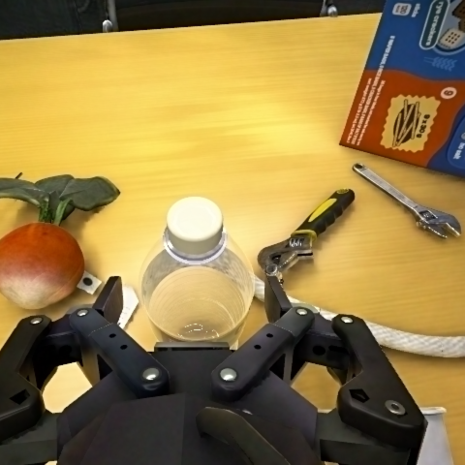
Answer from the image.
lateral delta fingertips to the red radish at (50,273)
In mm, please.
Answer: left 131
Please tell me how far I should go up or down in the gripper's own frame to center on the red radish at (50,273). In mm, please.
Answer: down 32
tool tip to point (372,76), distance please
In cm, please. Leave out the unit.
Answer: 35.4
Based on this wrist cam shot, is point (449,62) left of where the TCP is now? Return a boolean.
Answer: false
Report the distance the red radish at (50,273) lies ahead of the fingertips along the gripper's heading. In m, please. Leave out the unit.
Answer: 0.078
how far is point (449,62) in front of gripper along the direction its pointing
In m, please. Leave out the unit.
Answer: 0.200
